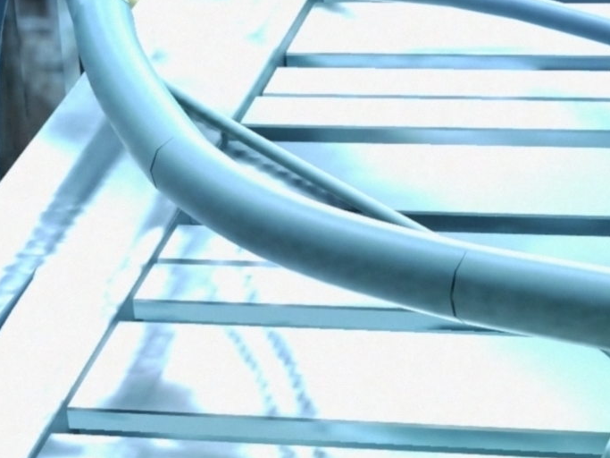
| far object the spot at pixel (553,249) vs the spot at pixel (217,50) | the spot at pixel (217,50) |
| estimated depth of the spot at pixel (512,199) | 19.4 inches |
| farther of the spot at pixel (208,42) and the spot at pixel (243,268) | the spot at pixel (208,42) |
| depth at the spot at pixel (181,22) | 23.0 inches |
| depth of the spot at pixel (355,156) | 20.3 inches |
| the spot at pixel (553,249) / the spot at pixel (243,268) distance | 2.3 inches |
